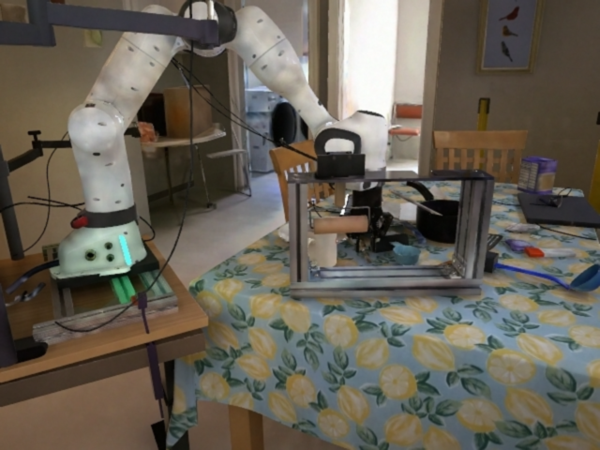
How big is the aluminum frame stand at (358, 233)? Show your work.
True size ≈ 42.0 cm
Edges: (288, 235), (488, 232)
Apparent size = √((488 − 288)² + (235 − 232)²) = 200 px
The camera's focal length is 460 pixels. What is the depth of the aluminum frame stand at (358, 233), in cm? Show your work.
Distance = focal length × true size / apparent size = 460 × 42.0 / 200 = 96.6 cm
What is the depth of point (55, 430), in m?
1.694
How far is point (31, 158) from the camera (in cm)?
137.4
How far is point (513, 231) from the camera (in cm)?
142.6
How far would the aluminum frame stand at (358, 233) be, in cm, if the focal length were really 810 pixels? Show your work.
Distance = focal length × true size / apparent size = 810 × 42.0 / 200 = 170.1 cm
